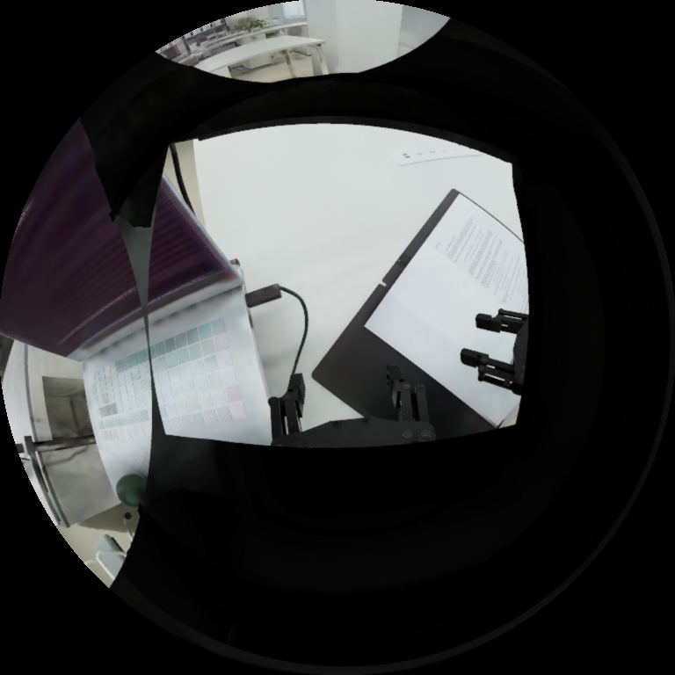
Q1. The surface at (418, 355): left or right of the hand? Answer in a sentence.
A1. For alignment with the surface at (418, 355), the direction of travel is right.

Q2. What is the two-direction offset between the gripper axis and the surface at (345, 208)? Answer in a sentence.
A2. To face the surface at (345, 208) head-on, the hand should translate 2.5 centimeters right and 12.4 centimeters up.

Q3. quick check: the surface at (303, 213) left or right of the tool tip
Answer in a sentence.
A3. For alignment with the surface at (303, 213), the direction of travel is left.

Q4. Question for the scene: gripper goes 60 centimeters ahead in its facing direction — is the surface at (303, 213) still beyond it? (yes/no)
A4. no

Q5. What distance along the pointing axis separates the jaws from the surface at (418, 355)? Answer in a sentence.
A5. The forward distance from the fingertips along the gripper's axis to the surface at (418, 355) is 13.7 centimeters.

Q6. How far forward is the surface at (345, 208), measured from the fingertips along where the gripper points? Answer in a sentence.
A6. Ignoring sideways offset, the surface at (345, 208) is ahead of the fingertips along the tool axis by 32.9 centimeters.

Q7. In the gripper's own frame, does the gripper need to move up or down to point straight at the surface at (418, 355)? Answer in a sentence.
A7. For pointing at the surface at (418, 355), the required vertical shift in the end effector's frame is down.

